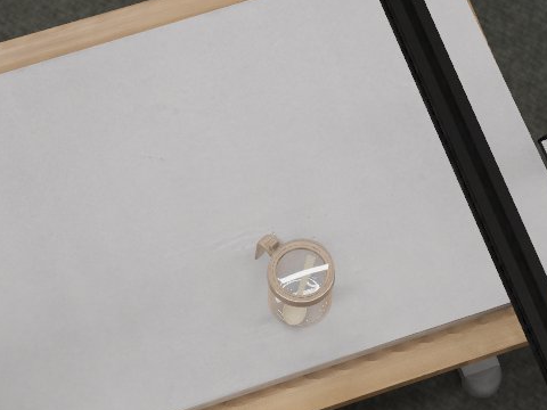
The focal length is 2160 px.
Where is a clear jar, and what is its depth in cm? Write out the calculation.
Position in the image: (304, 292)
Opposite edges: (267, 286), (334, 266)
Apparent size = √((334 − 267)² + (286 − 266)²) = 70 px
Real size ≈ 8.5 cm
Depth = focal length × real size / apparent size = 2160 × 8.5 / 70 = 262.3 cm
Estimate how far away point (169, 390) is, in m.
2.60
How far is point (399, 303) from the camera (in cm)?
267.1
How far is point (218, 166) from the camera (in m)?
2.73
